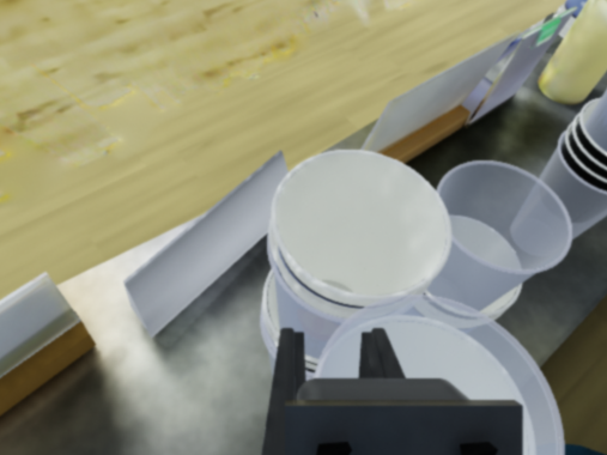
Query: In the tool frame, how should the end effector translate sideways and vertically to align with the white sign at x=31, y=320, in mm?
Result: left 211 millimetres, down 107 millimetres
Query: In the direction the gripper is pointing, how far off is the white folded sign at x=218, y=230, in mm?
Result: approximately 321 millimetres
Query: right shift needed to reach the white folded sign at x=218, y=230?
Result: no
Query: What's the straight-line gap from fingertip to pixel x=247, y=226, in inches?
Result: approximately 14.7 inches
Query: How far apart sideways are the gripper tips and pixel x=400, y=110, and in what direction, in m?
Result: right 0.099 metres
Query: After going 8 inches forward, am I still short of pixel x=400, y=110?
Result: yes
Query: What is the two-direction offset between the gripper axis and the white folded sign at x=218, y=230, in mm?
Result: left 85 millimetres, down 86 millimetres
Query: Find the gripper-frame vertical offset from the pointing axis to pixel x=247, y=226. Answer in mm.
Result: down 96 millimetres
